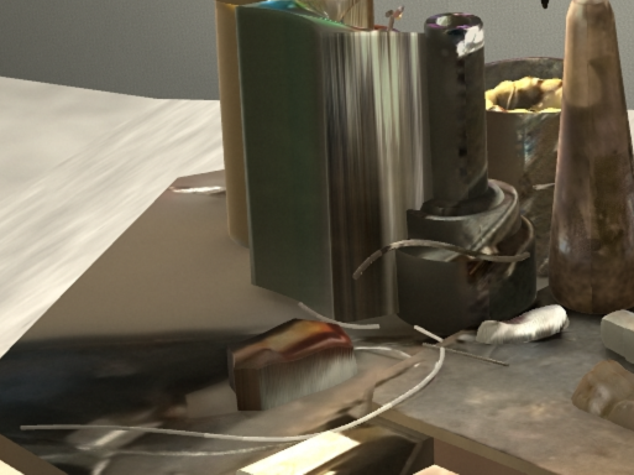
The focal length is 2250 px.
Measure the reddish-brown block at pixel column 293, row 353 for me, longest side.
0.13 m

